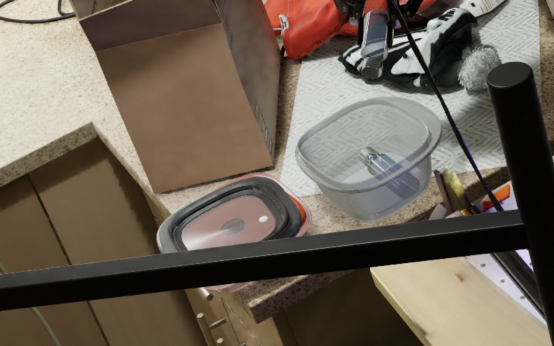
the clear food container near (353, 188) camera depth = 1.89 m
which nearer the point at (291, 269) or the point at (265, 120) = the point at (291, 269)
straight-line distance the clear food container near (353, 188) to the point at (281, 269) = 0.64 m
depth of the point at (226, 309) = 2.26 m
